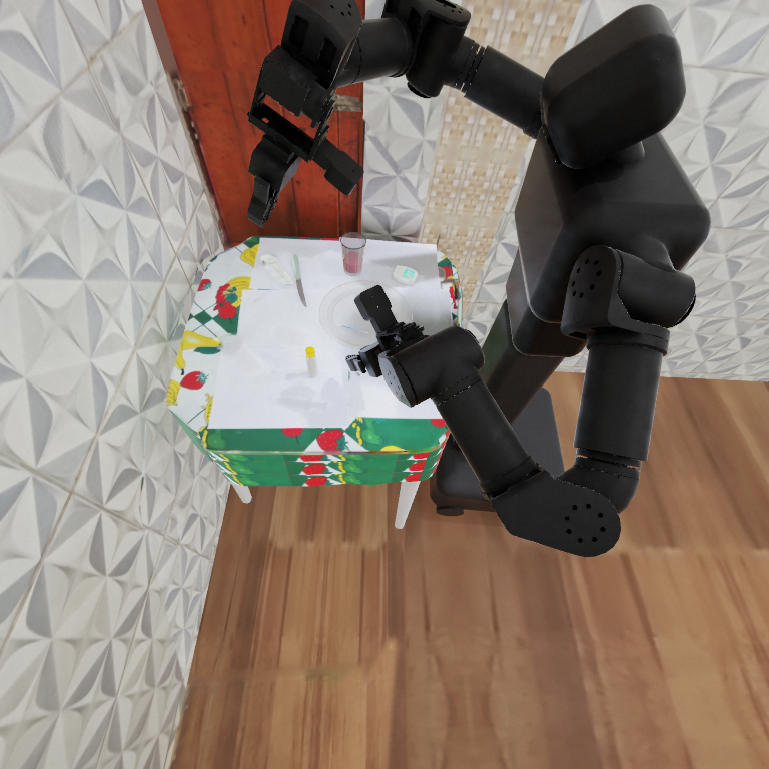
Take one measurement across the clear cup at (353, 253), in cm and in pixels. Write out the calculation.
Physical span ≈ 11.3 cm
Edge pixels: (353, 232), (353, 276)
Span in pixels = 276 - 232 = 44 px
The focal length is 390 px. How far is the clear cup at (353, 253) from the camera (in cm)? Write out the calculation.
Distance = focal length × physical span / span in pixels = 390 × 11.3 / 44 = 100.2 cm
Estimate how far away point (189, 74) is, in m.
0.89
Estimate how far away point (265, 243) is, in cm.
113.3
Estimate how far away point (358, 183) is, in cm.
110.3
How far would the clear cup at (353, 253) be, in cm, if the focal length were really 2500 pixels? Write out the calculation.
Distance = focal length × physical span / span in pixels = 2500 × 11.3 / 44 = 642.0 cm
